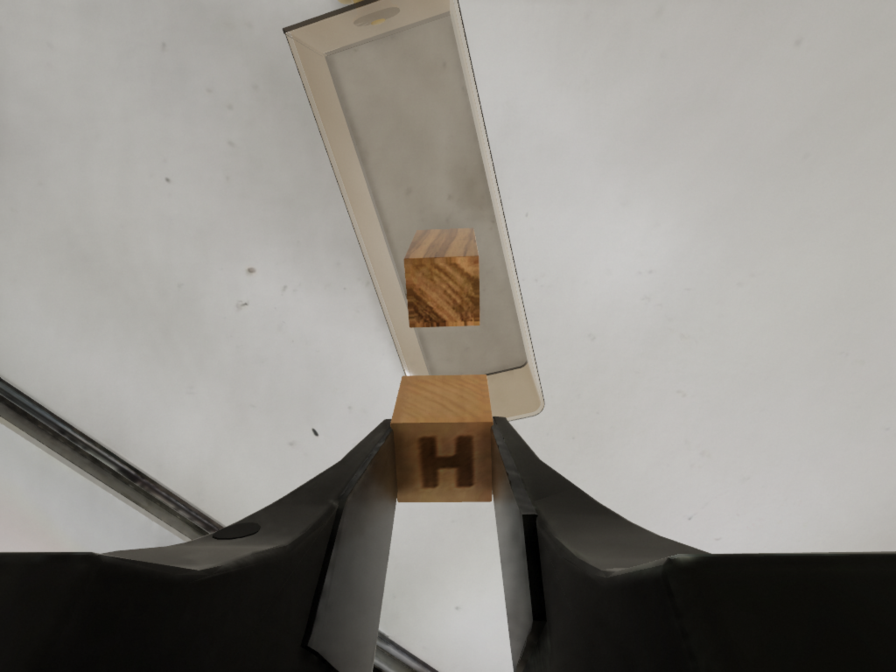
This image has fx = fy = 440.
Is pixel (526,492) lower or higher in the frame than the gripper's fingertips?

lower

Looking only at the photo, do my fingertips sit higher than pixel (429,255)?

no

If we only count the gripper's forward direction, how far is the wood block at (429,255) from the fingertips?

approximately 66 millimeters

